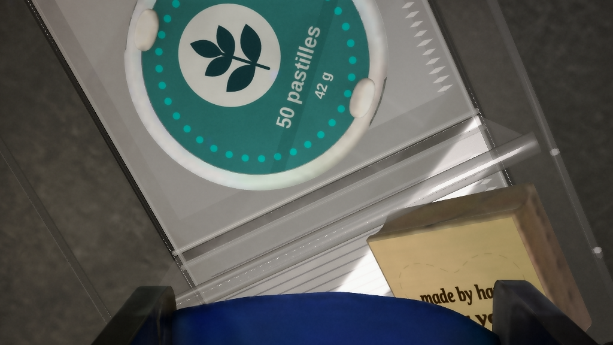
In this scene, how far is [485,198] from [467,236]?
0.02 meters

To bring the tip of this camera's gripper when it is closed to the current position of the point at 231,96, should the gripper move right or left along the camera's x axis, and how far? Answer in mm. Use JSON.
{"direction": "left", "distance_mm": 28}

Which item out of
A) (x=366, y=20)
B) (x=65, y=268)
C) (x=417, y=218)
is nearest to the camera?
(x=366, y=20)

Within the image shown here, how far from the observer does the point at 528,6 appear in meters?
0.22

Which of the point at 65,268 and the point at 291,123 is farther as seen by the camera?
the point at 65,268

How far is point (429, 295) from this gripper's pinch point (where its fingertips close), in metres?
0.08

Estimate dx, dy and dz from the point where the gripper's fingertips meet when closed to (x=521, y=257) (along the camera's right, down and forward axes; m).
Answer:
(0.054, -0.007, 0.052)

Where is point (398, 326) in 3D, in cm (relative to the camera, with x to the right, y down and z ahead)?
(1.8, 2.9, 13.3)

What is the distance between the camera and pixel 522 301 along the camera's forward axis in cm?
12.1

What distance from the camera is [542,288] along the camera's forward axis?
0.20 m

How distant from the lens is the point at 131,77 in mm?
206

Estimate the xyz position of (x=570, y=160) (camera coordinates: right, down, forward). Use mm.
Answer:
(88, -4, 233)

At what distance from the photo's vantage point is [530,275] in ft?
0.64

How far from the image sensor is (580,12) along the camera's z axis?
222 mm

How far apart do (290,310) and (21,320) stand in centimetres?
15.5

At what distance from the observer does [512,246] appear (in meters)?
0.20

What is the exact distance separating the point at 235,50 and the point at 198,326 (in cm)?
9.6

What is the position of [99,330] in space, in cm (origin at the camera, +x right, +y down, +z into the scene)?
(-7.4, 5.7, 25.1)

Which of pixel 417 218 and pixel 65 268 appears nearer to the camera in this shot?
pixel 417 218

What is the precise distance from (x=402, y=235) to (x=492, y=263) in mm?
28

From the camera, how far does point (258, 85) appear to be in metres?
0.21

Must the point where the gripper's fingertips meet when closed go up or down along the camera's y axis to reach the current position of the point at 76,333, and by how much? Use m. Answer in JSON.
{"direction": "down", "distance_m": 0.026}

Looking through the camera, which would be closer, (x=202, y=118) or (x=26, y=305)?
(x=202, y=118)

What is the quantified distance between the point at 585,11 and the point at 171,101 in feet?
0.44

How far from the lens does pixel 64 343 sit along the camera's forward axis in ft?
0.82

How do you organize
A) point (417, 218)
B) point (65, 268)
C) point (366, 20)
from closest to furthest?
point (366, 20) → point (417, 218) → point (65, 268)

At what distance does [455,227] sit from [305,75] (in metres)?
0.06
